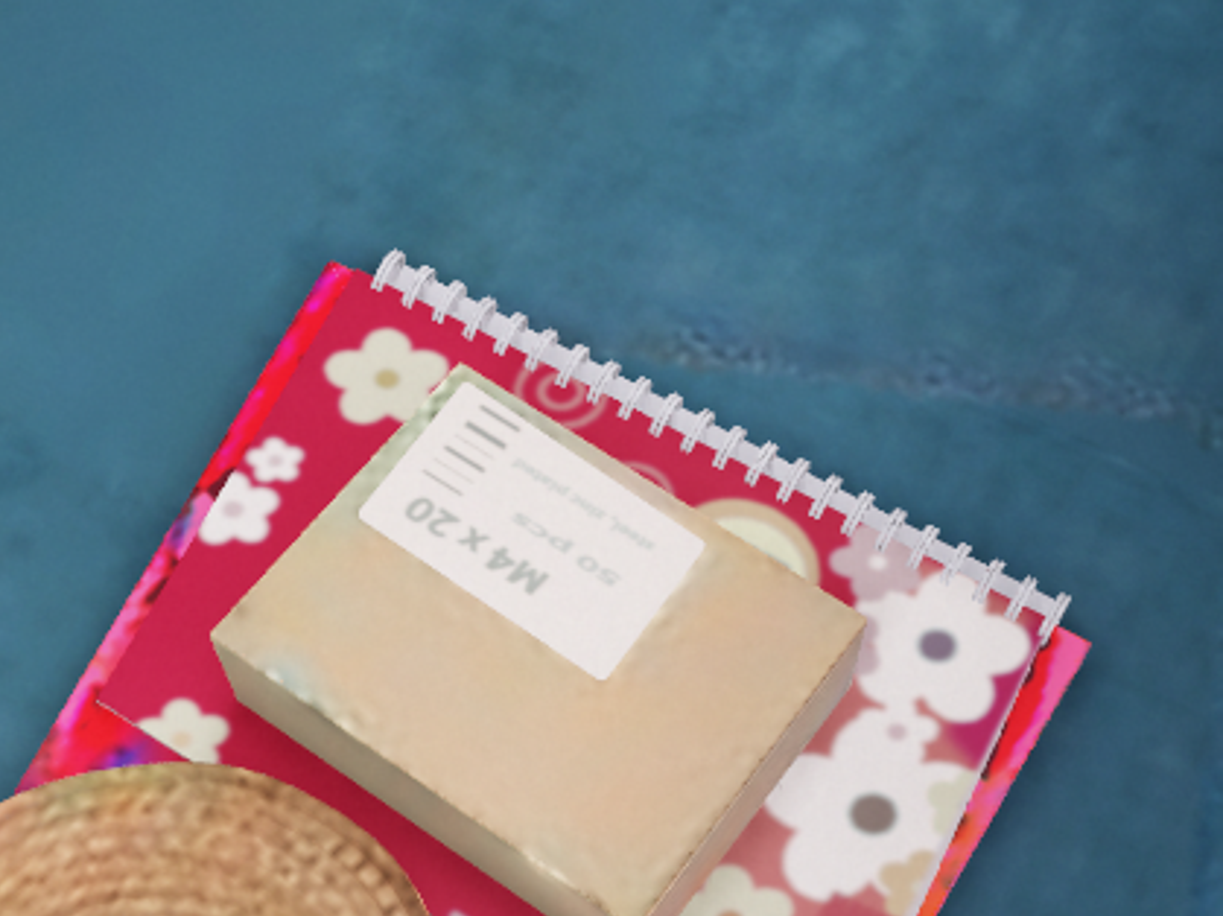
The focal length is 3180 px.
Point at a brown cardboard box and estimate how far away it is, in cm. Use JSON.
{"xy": [529, 678], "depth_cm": 72.3}
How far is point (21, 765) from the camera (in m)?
0.80
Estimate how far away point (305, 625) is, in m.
0.73
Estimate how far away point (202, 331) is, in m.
0.82
